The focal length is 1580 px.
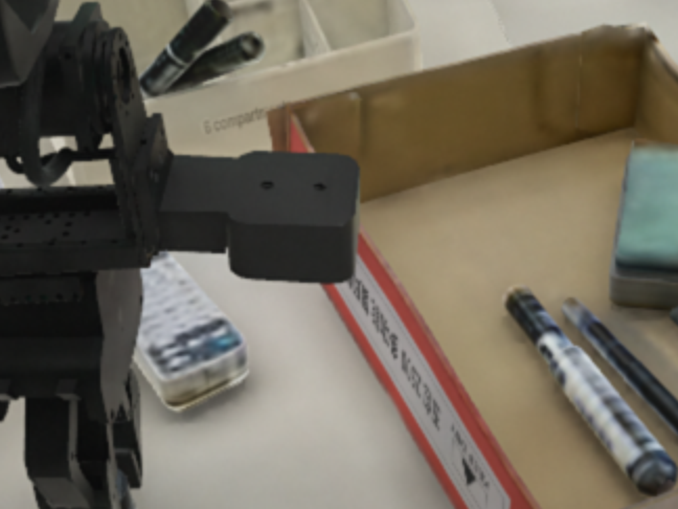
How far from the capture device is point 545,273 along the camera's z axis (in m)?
0.841

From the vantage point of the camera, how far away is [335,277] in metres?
0.590

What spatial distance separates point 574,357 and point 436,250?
13.3 cm

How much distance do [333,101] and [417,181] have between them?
7.8 cm

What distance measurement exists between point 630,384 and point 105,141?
1.116 feet

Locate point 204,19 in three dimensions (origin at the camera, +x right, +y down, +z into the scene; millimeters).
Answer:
(-75, -130, 879)

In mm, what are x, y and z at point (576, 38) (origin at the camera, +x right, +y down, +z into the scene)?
(137, -124, 906)

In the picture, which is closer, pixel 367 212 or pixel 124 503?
pixel 124 503

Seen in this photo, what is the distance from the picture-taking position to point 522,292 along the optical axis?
80.3 cm

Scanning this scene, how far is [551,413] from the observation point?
29.78 inches

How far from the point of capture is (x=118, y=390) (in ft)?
2.079

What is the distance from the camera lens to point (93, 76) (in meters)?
0.551

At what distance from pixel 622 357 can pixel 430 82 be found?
0.209m

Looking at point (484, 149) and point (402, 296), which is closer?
point (402, 296)

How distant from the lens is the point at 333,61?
3.073 ft

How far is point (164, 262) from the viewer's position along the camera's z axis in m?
0.840

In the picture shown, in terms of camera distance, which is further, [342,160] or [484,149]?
[484,149]
